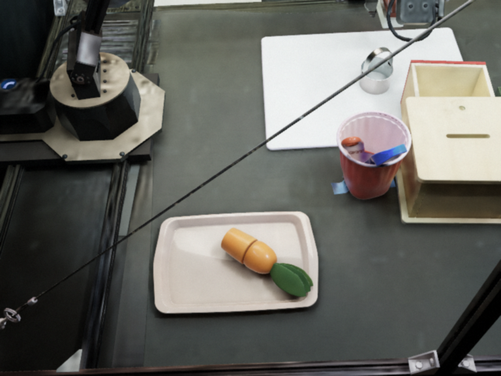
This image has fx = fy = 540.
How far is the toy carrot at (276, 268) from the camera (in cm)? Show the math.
True size ≈ 9.8 cm
Edge pixels: (247, 249), (309, 291)
Size in pixels = sqrt((309 - 247)^2 + (291 - 249)^2) = 75 px
Distance = focal length * true size / size in pixels = 540 * 9.8 / 75 = 70.6 cm
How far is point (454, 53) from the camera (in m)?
0.980
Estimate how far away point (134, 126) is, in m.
0.874
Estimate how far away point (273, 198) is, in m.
0.820
